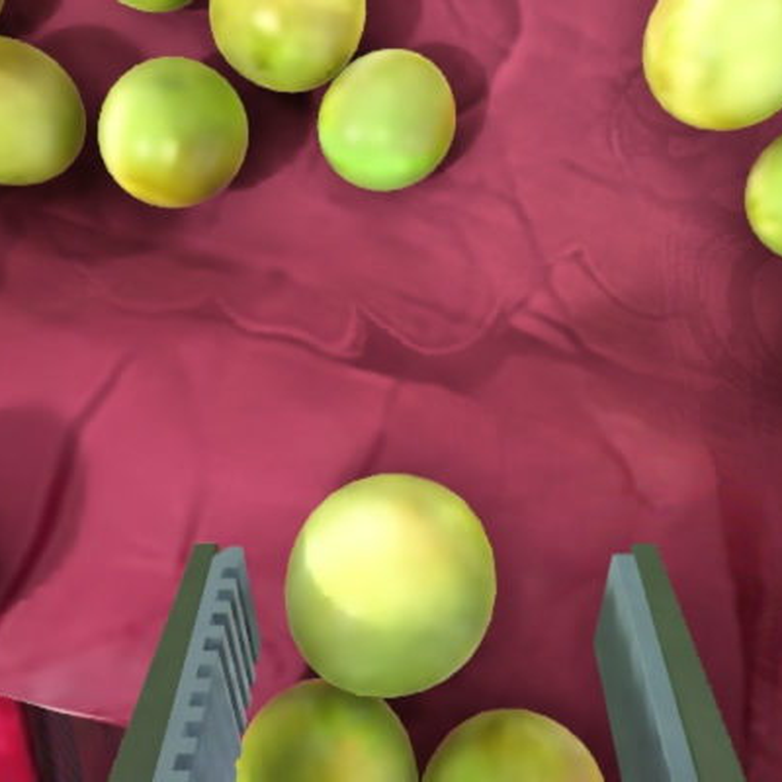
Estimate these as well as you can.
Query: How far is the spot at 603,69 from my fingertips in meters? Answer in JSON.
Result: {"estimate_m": 0.140}
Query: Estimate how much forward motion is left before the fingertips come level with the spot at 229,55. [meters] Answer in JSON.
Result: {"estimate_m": 0.109}
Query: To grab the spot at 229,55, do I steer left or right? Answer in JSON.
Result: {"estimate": "left"}
